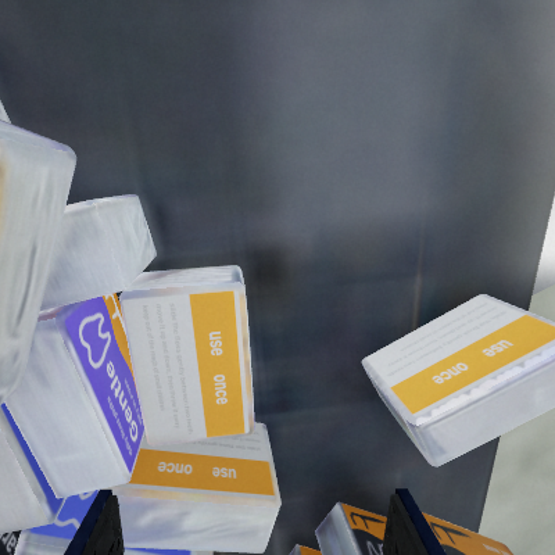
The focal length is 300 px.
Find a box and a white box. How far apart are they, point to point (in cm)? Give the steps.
Box: at (437, 369), depth ≈ 15.8 cm
White box: at (172, 336), depth ≈ 14.0 cm
Difference across the image ≈ 13.5 cm
Depth difference = 15.8 - 14.0 = 1.8 cm
Distance = √(difference across the image² + depth difference²) = √(13.5² + 1.8²) = 13.6 cm
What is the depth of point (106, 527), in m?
0.088
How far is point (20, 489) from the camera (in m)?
0.131
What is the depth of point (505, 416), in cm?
14.4
